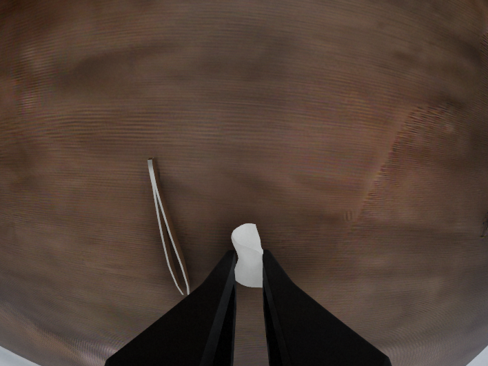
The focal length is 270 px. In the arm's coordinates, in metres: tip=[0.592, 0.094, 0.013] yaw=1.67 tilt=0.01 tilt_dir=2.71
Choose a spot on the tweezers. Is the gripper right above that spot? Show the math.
Tweezers: at (161, 203)
Where the gripper would land: (248, 236)
Gap right in the image ~ -0.038 m
Gap up in the image ~ 0.023 m
Image right, in the arm's axes = (cos(yaw), sin(yaw)) = (cos(1.67), sin(1.67)) = (-0.099, 0.995)
Image up, in the arm's axes = (-sin(yaw), cos(yaw)) = (-0.995, -0.099)
Move = gap right * image right + gap up * image up = -0.038 * (-0.099, 0.995) + 0.023 * (-0.995, -0.099) = (-0.019, -0.040) m
New position = tip + move = (0.592, 0.094) + (-0.019, -0.040) = (0.573, 0.054) m
Distance to move = sqrt((-0.019)**2 + (-0.040)**2) = 0.044 m
Lined up (within 0.02 m)? 0.044 >= 0.02, so no
